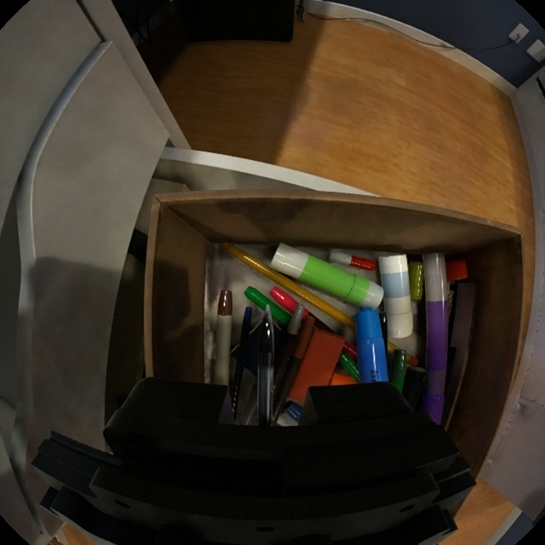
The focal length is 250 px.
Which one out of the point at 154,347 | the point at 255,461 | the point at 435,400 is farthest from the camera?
the point at 435,400

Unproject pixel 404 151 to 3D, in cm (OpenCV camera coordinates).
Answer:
(43.2, -39.6, 67.6)

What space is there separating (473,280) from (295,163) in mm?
608

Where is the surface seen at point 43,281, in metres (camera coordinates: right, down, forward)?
(-0.113, 0.004, 0.087)

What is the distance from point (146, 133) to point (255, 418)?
213mm

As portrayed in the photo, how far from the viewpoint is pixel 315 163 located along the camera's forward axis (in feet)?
2.183

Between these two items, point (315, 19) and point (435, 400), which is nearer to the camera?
point (435, 400)

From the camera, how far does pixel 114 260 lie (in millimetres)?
150

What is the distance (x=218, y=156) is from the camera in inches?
7.50

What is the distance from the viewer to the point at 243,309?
0.173 meters

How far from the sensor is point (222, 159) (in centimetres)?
19.0

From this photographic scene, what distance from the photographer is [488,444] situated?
9.2 cm

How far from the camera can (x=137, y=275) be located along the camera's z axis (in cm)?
22.2

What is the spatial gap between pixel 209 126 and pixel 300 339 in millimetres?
742

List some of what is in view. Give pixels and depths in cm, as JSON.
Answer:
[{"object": "green glue stick", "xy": [293, 257], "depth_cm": 15.7}, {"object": "brown writing implement", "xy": [301, 346], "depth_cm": 15.5}, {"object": "white glue stick", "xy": [398, 327], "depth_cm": 15.3}, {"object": "purple marker", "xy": [434, 356], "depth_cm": 14.5}, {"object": "red eraser", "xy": [322, 360], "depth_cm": 15.4}, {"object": "thin dark blue pen", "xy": [244, 334], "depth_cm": 15.6}]

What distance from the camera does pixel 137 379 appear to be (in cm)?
22.0

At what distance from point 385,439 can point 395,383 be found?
0.487 feet

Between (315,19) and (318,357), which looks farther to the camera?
(315,19)
